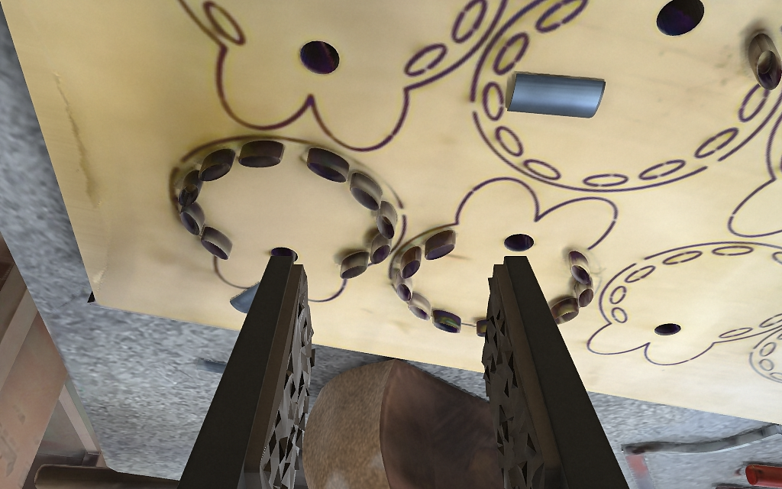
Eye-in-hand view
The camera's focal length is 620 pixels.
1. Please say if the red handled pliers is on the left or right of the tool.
Right
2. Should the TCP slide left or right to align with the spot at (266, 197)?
Left
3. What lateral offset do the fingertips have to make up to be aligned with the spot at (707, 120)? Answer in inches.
Right 3.4 inches
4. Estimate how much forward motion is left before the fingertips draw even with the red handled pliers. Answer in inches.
7.2 inches
